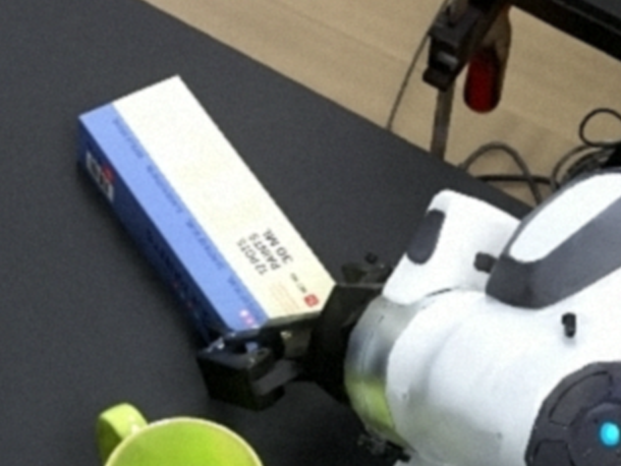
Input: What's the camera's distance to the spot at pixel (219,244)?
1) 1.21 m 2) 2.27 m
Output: 1) 1.21 m
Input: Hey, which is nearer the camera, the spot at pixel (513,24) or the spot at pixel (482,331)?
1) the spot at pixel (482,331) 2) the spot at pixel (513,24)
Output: 1) the spot at pixel (482,331)
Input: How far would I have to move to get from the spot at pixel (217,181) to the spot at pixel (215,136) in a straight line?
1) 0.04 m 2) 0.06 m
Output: 1) 0.04 m
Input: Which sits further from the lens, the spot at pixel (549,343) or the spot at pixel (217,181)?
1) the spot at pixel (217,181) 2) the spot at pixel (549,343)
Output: 1) the spot at pixel (217,181)
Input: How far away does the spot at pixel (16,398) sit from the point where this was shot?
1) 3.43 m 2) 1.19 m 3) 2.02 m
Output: 2) 1.19 m
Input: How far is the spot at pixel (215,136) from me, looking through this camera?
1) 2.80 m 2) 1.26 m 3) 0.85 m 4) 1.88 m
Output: 2) 1.26 m
